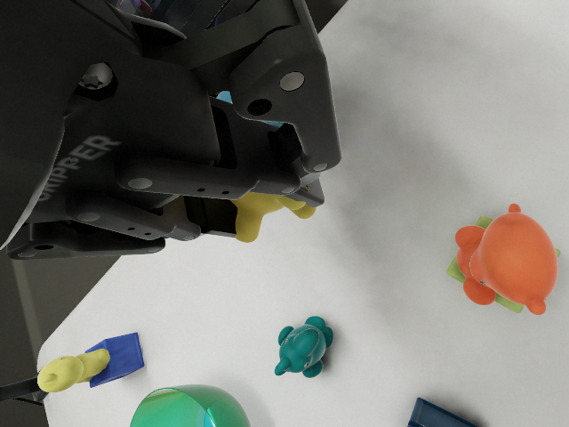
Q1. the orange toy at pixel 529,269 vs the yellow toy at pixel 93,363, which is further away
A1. yellow toy

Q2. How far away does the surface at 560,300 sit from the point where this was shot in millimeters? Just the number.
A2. 261

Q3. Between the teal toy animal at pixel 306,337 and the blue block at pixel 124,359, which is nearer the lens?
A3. teal toy animal

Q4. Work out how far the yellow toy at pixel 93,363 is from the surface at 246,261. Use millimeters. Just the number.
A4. 252

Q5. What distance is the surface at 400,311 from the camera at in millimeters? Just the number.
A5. 319

